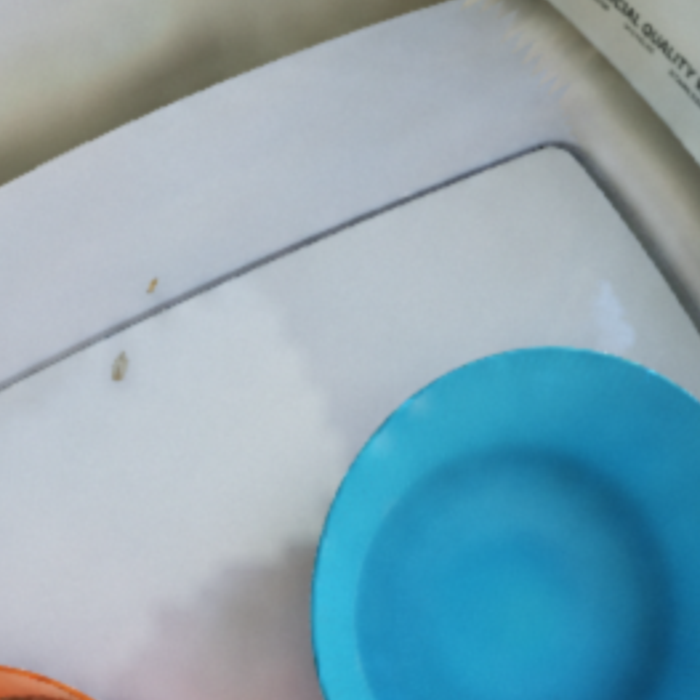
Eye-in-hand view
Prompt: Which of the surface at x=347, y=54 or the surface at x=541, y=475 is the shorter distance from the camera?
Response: surface at x=541, y=475

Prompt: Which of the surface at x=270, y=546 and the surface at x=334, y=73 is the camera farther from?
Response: surface at x=334, y=73

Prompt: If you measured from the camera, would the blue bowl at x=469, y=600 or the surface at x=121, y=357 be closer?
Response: blue bowl at x=469, y=600

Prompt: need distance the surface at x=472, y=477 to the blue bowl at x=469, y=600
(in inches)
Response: 1.4

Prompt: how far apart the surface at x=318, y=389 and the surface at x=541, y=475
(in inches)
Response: 2.9

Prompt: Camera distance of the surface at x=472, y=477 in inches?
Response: 7.8

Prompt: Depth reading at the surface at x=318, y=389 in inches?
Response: 8.4

